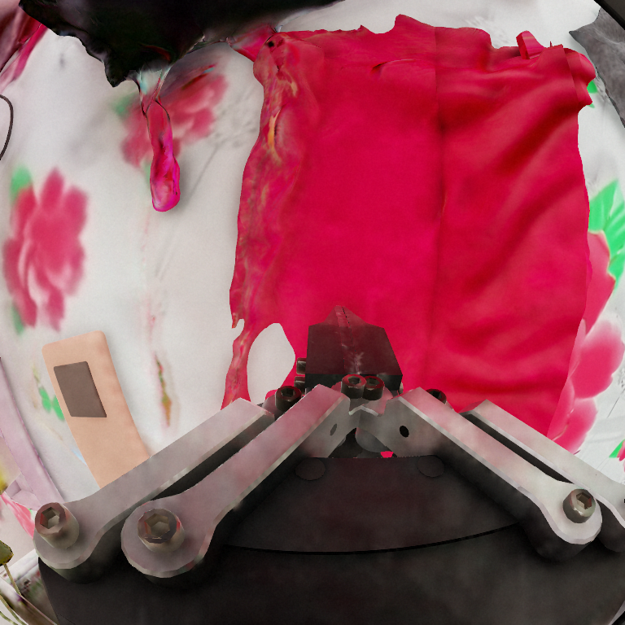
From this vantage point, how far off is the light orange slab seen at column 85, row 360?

Looks like 6.1 inches.

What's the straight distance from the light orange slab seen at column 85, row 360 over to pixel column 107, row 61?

Roughly 7.0 inches in a straight line.

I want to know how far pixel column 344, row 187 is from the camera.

Its depth is about 5.2 inches.

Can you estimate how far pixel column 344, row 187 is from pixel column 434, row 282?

2.3 inches

